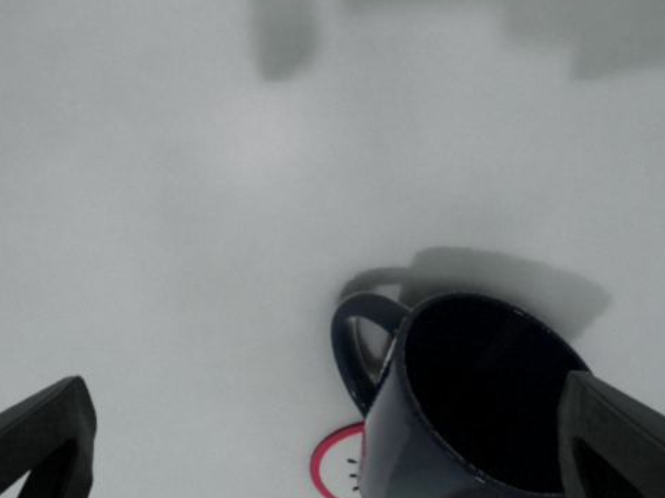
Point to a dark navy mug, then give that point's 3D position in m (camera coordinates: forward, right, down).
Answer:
(427,458), at (0.168, 0.032, 0.070)

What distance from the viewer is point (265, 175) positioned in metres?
0.196

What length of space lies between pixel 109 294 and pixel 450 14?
0.188 meters

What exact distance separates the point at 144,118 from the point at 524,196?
0.486 feet

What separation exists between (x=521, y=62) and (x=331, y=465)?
238 millimetres

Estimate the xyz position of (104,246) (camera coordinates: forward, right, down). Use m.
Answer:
(0.219, -0.102, -0.001)

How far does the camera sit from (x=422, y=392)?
0.251 meters

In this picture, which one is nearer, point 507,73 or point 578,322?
point 507,73

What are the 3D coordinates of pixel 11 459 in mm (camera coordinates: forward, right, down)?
(76, -50, 33)

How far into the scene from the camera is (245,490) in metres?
0.320

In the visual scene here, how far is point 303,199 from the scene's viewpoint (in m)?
0.201

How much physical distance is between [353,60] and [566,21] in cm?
6.8

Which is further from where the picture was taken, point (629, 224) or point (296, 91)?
point (629, 224)

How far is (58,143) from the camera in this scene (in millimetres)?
193

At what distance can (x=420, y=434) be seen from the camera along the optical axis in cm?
16.6

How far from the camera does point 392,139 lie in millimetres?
186

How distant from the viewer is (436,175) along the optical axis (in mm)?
193

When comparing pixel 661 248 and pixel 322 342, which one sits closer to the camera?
pixel 661 248
